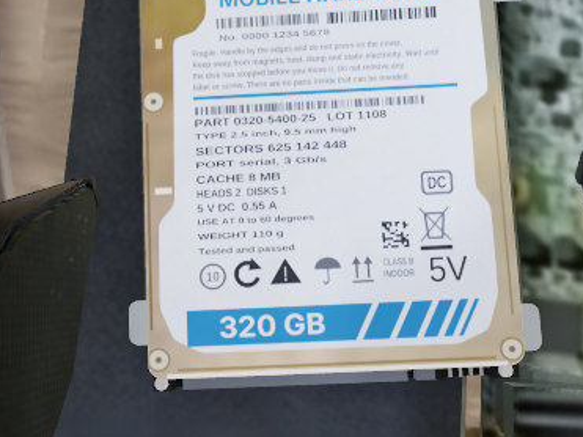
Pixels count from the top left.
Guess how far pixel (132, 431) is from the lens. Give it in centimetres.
12.8
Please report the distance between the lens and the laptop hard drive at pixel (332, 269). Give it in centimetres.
12.1
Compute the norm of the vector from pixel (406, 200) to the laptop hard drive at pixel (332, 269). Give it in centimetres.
1.9
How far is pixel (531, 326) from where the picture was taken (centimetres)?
12.1
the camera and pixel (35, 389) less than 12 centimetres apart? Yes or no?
Yes
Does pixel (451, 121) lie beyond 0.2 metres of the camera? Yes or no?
No
